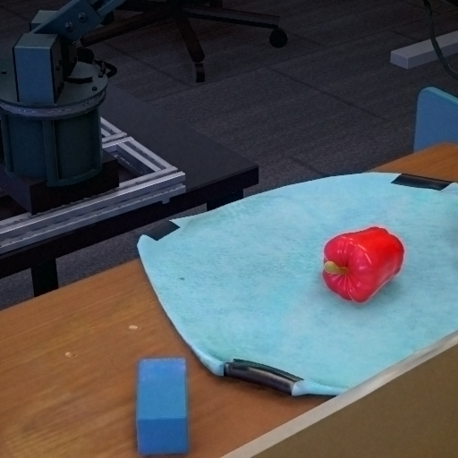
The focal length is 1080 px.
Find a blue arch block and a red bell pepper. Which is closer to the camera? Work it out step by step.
Blue arch block: pixel (153, 378), depth ≈ 66.9 cm
Red bell pepper: pixel (360, 275), depth ≈ 76.8 cm
Depths: 66.9 < 76.8
Closer: blue arch block
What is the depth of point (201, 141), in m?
1.101
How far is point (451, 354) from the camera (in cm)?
46.5
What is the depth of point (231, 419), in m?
0.679
